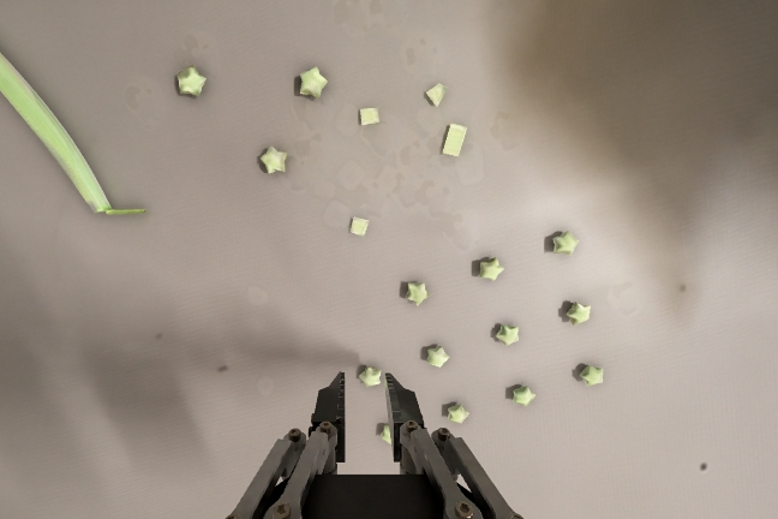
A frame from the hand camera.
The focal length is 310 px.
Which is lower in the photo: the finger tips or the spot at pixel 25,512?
the spot at pixel 25,512
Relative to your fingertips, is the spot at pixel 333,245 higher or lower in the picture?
higher
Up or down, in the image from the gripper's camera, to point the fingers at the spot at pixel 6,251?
up
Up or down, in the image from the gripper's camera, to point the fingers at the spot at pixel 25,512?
down
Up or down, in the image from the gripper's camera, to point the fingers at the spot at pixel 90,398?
down
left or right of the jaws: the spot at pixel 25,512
left
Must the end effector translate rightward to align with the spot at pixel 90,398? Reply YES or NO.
NO
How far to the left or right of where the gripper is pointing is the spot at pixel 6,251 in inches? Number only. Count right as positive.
-9.3
